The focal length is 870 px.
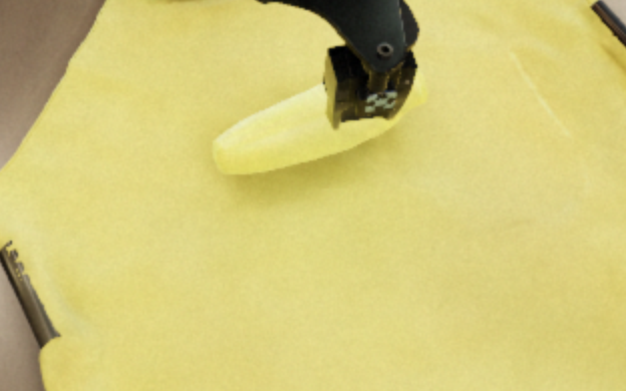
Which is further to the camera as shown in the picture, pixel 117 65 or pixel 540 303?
pixel 117 65

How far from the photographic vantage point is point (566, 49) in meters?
0.443

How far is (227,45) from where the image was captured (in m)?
0.438

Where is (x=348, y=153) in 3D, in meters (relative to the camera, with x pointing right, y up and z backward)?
(0.017, 0.020, -0.414)

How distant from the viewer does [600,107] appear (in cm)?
43.1

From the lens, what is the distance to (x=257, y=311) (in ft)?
1.243

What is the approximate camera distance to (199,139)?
0.414m

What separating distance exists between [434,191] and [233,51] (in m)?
0.123

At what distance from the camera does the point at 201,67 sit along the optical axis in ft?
1.416

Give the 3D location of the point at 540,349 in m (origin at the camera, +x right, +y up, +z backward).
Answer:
(0.097, -0.066, -0.378)

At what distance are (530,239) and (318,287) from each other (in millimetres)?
99

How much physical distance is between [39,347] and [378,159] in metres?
0.176

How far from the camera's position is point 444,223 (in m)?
0.401

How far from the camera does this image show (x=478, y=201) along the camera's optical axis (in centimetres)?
40.5

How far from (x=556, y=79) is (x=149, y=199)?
20.9 cm

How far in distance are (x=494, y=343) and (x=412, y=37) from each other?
15.3 centimetres

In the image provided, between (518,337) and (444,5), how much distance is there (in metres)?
0.178

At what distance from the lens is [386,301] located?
1.259 feet

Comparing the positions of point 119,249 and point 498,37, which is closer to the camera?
point 119,249

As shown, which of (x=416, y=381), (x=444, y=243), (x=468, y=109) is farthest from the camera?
(x=468, y=109)

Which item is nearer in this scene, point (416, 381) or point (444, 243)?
point (416, 381)

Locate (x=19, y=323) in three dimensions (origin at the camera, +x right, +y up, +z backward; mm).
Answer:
(-128, -56, -373)

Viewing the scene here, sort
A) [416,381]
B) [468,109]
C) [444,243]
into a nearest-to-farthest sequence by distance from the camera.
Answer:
[416,381] < [444,243] < [468,109]
